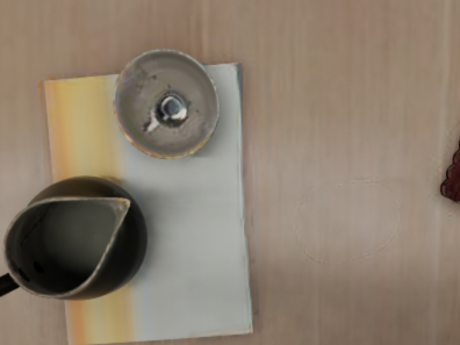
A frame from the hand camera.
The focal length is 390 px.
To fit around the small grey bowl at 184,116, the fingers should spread 0.074 m.
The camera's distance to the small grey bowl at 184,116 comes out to 0.288 m.
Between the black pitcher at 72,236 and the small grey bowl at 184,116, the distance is 0.126 m.
